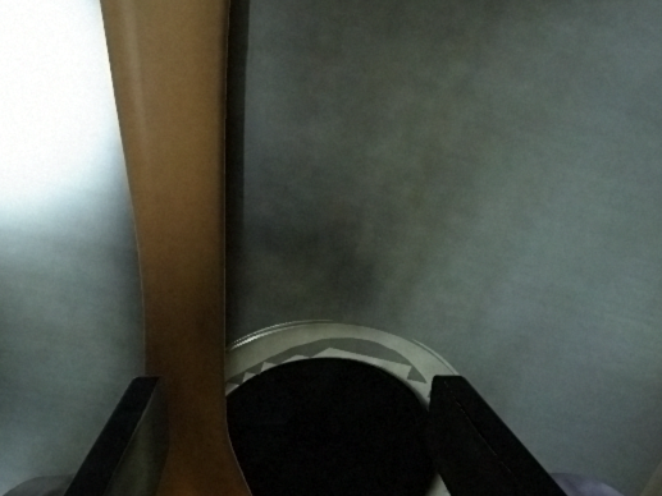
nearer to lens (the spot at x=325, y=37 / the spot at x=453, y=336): The spot at x=325, y=37
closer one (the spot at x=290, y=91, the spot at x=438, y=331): The spot at x=290, y=91
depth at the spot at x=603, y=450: 14 cm
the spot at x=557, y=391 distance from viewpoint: 14 cm
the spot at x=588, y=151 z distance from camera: 12 cm
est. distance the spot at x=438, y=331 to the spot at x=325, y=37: 9 cm
